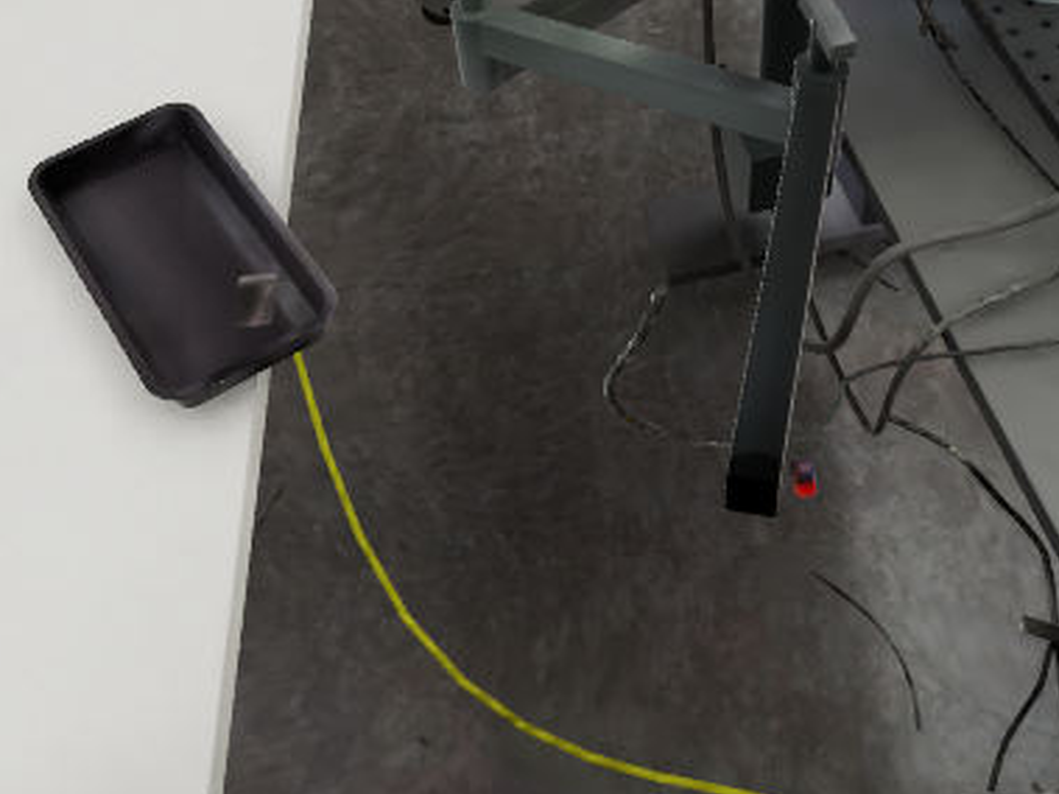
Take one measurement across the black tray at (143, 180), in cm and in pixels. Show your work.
Actual size ≈ 12.0 cm
Edges: (95, 302), (267, 198)
Apparent size = sqrt((267 - 95)^2 + (302 - 198)^2) = 201 px
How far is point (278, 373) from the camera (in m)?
1.789
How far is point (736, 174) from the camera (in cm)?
95.5
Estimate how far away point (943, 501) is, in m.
1.604
